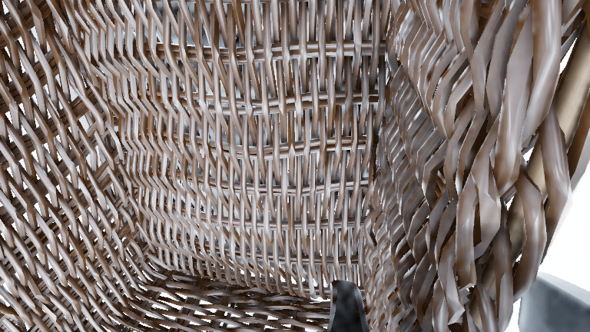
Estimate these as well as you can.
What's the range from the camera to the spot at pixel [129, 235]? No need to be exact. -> 0.22 m
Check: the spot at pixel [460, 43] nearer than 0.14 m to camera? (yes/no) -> yes
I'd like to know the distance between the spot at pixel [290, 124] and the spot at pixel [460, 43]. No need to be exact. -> 0.09 m
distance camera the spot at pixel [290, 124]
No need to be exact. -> 0.16 m
